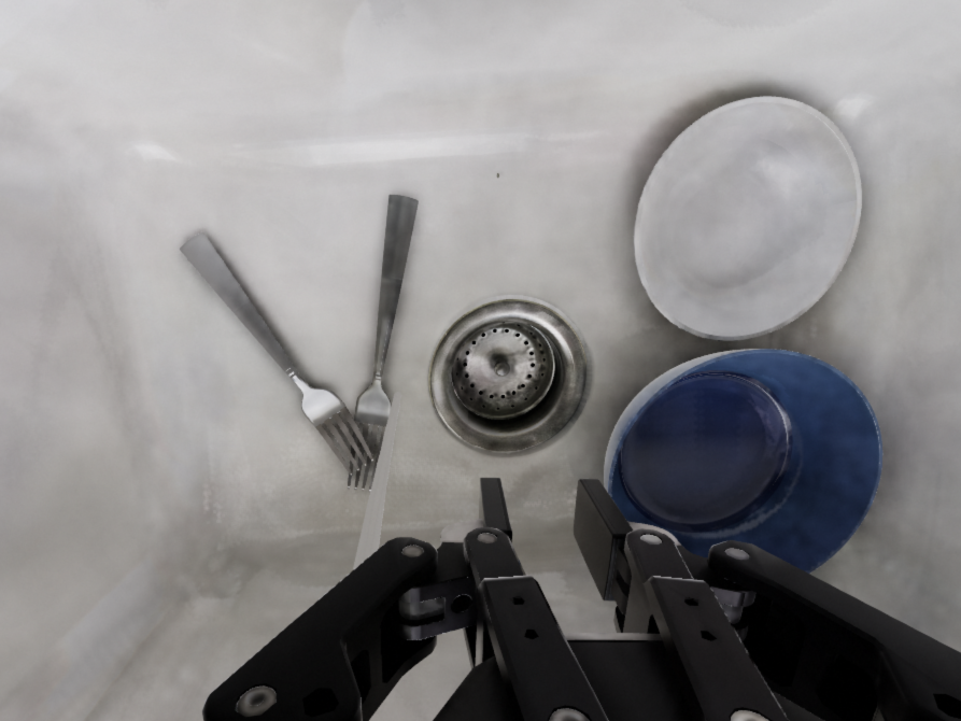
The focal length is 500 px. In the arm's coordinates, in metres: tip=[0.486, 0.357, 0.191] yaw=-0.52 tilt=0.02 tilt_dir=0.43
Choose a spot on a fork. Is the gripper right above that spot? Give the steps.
Fork: pixel (323, 408)
Spot straight below the gripper: (483, 374)
Error right in the picture ≈ -0.119 m
Error up in the picture ≈ -0.019 m
Picture right, in the arm's axes = (cos(yaw), sin(yaw)) = (cos(-0.52), sin(-0.52)) = (0.868, -0.497)
Picture up, in the arm's axes = (-sin(yaw), cos(yaw)) = (0.497, 0.868)
Move = error right × picture right + error up × picture up = -0.119 × (0.868, -0.497) + (-0.019) × (0.497, 0.868) = (-0.113, 0.043) m
Target = tip + move = (0.486, 0.357) + (-0.113, 0.043) = (0.373, 0.400) m
Length of the move = √((-0.113)² + 0.043²) = 0.121 m
Lined up (within 0.02 m)? 0.121 ≥ 0.02, so no
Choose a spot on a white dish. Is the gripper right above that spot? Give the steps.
White dish: pixel (774, 205)
Spot straight below the gripper: (483, 374)
Error right in the picture ≈ 0.181 m
Error up in the picture ≈ 0.122 m
Picture right, in the arm's axes = (cos(yaw), sin(yaw)) = (cos(-0.52), sin(-0.52)) = (0.868, -0.497)
Picture up, in the arm's axes = (-sin(yaw), cos(yaw)) = (0.497, 0.868)
Move = error right × picture right + error up × picture up = 0.181 × (0.868, -0.497) + 0.122 × (0.497, 0.868) = (0.218, 0.016) m
Target = tip + move = (0.486, 0.357) + (0.218, 0.016) = (0.704, 0.373) m
Length of the move = √(0.218² + 0.016²) = 0.219 m
Lined up (within 0.02 m)? 0.219 ≥ 0.02, so no
